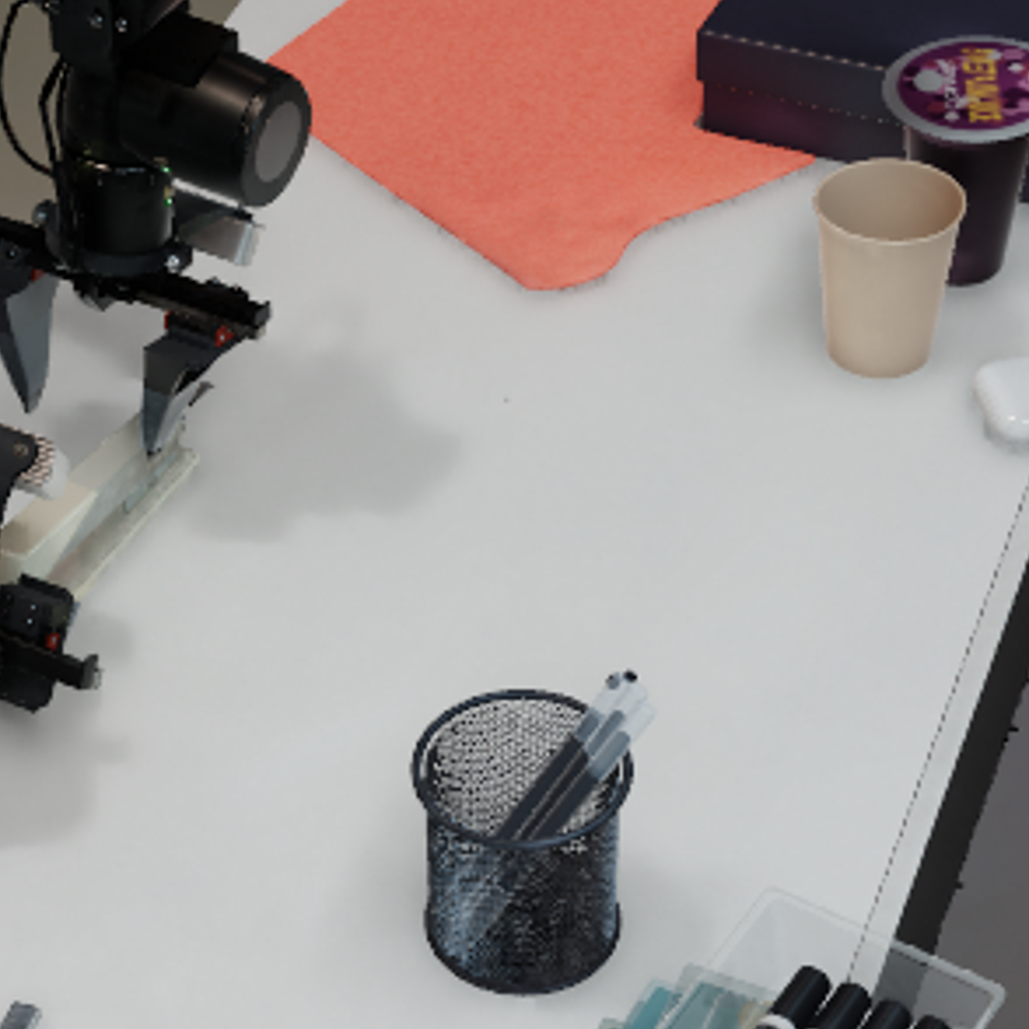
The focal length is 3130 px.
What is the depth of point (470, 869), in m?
1.295
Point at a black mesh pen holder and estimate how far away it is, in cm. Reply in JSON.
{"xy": [568, 911], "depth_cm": 130.5}
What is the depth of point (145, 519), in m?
1.583
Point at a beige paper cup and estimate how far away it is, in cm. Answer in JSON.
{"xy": [890, 229], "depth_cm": 163.0}
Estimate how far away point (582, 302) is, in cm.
169.6
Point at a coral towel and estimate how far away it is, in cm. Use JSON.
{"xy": [537, 57], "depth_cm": 187.1}
